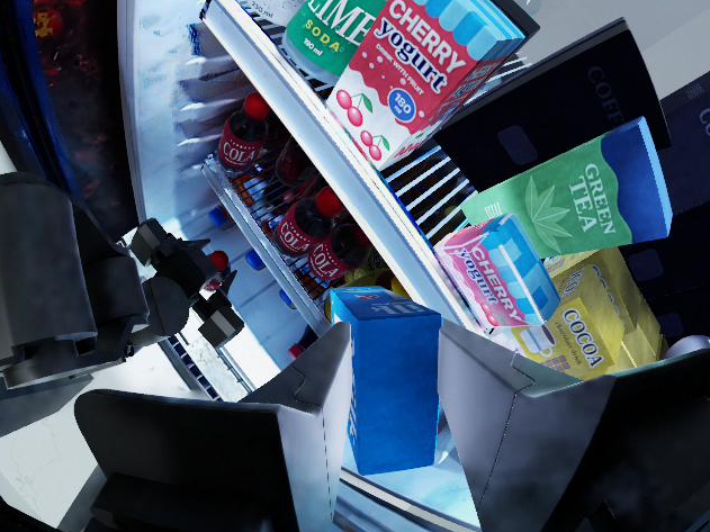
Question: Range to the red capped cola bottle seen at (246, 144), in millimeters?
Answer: About 363 millimeters.

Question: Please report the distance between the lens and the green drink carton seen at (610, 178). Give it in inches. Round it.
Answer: About 5 inches.

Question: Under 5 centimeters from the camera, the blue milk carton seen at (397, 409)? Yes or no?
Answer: No.

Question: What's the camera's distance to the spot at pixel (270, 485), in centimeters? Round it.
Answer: About 4 centimeters.

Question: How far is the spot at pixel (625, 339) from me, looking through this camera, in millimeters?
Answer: About 167 millimeters.

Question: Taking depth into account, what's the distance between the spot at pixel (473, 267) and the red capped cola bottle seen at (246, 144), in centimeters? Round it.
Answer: About 29 centimeters.

